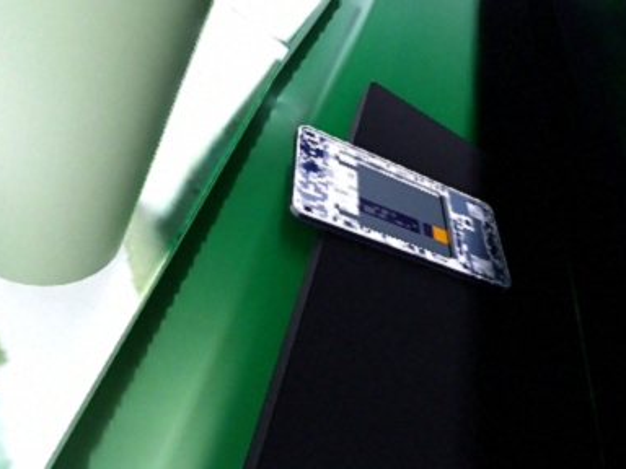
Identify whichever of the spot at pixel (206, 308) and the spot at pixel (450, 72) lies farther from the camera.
the spot at pixel (450, 72)
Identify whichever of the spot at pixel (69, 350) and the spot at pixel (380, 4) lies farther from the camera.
the spot at pixel (380, 4)
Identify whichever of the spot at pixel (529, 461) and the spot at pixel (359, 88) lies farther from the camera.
the spot at pixel (359, 88)
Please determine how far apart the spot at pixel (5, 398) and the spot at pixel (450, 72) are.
about 542 mm
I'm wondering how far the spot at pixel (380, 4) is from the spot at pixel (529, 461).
about 508 mm
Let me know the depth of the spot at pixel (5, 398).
about 156 mm
